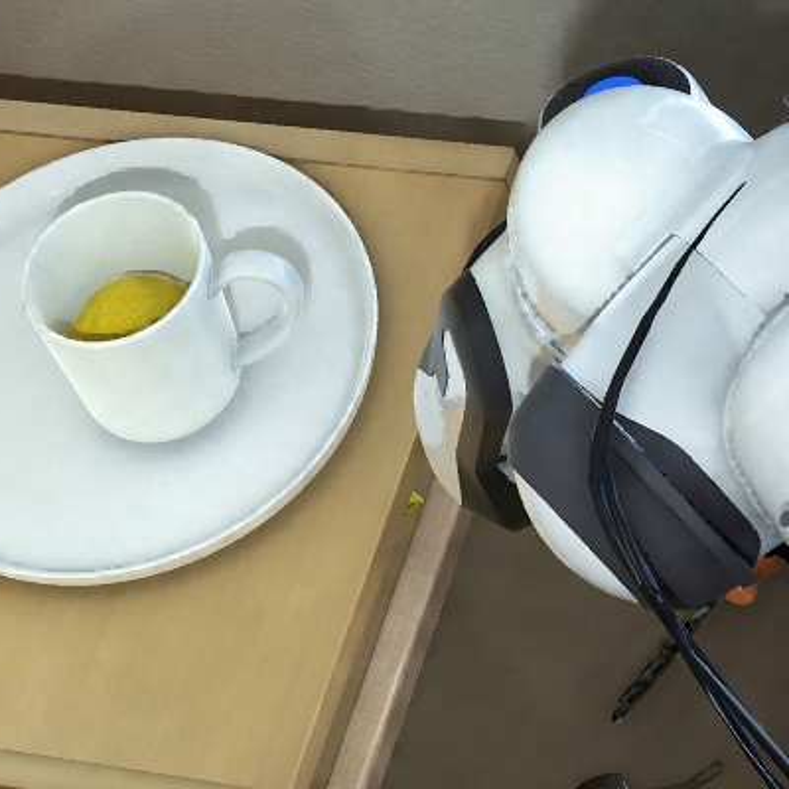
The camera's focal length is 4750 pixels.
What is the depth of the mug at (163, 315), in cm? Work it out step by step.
Actual size ~ 12.0 cm
Edge pixels: (57, 217), (238, 383)
Size in pixels = sqrt((238 - 57)**2 + (383 - 217)**2) = 246 px
Depth = focal length * actual size / size in pixels = 4750 * 12.0 / 246 = 231.7 cm
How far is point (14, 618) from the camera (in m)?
2.291
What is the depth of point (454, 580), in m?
2.449
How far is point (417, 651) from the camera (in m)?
2.264
